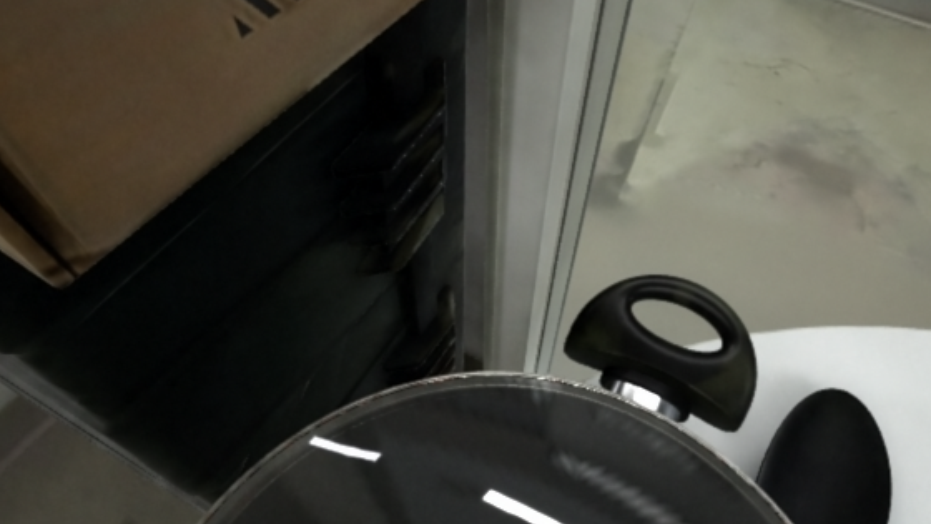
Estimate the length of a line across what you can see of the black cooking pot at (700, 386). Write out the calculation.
True size ~ 7.9 cm
Edges: (585, 305), (756, 384)
Size in pixels = sqrt((756 - 585)**2 + (384 - 305)**2) = 188 px
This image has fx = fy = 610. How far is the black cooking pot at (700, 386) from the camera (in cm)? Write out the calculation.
Distance = focal length * true size / size in pixels = 610 * 7.9 / 188 = 25.6 cm
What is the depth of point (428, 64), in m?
0.413
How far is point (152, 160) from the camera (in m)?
0.159
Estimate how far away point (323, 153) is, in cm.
35.6
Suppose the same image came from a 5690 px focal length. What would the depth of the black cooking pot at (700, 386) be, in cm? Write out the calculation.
Distance = focal length * true size / size in pixels = 5690 * 7.9 / 188 = 239.1 cm
